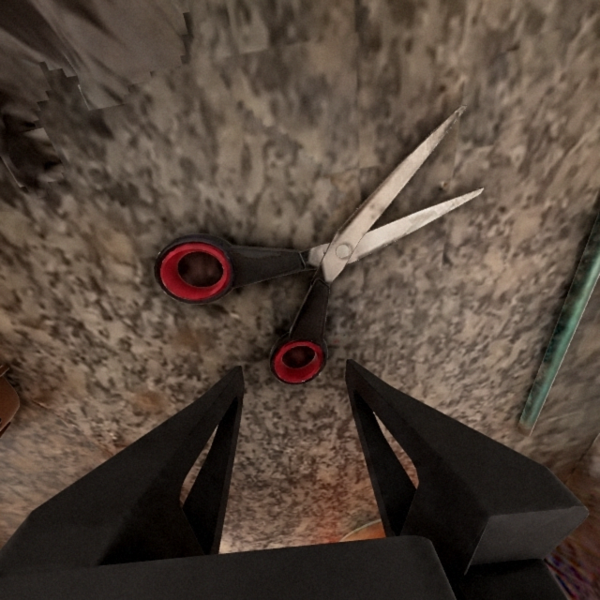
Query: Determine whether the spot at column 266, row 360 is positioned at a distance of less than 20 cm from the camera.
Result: yes
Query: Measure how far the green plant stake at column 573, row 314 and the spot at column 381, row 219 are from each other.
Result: 11.6 cm
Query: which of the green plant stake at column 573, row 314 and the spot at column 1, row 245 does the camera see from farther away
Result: the green plant stake at column 573, row 314
